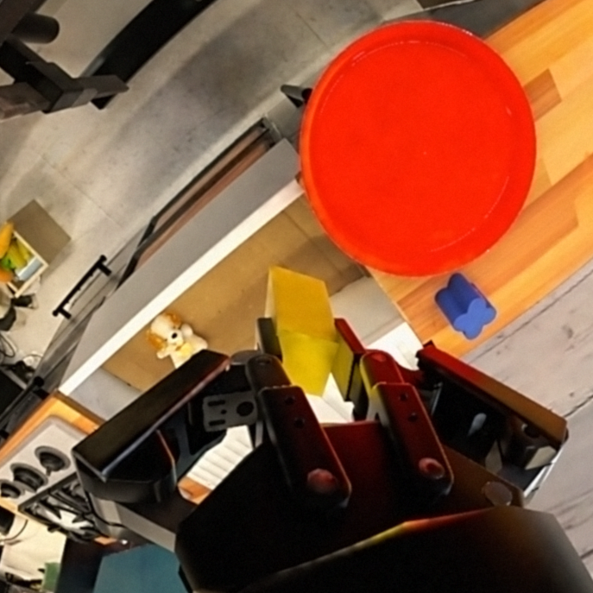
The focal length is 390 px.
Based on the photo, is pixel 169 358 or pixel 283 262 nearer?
pixel 283 262

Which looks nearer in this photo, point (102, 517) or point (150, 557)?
point (102, 517)

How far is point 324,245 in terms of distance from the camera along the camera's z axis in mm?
392

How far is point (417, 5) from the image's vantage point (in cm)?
64.7

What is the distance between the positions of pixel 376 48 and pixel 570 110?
181 mm

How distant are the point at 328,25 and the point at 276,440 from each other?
824mm

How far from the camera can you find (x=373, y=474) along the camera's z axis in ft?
0.27

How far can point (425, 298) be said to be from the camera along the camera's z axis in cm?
32.7

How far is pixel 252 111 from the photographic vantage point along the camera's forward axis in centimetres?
73.7

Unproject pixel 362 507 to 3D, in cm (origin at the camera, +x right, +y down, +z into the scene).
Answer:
(1.5, 4.3, 7.2)

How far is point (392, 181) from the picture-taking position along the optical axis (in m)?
0.26

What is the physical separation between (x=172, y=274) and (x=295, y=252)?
130 millimetres

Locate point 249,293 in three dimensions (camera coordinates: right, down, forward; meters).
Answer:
(-0.050, -0.003, 0.411)

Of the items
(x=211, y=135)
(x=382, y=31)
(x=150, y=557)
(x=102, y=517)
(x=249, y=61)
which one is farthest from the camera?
(x=211, y=135)

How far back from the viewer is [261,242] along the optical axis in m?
0.38

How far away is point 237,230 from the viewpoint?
28.6 cm

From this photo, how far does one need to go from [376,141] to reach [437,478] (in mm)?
226
